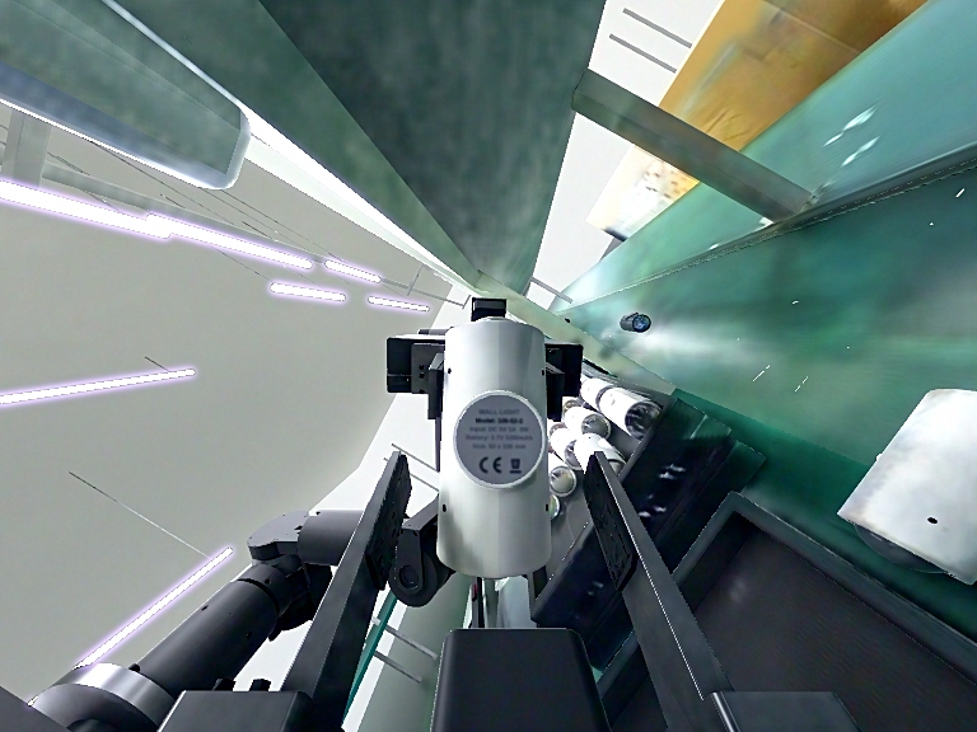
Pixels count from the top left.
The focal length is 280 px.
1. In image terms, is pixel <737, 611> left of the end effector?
No
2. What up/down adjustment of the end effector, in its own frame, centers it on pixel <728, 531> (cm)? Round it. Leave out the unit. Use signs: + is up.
-17
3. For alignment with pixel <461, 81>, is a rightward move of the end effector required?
No
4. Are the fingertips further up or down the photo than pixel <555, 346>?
Down
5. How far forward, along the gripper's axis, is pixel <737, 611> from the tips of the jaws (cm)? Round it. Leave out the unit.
2
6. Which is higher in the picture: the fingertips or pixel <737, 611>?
The fingertips
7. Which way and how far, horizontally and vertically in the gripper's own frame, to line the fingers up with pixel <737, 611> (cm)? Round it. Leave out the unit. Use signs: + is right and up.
22, -21
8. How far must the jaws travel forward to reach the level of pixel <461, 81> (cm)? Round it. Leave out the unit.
17
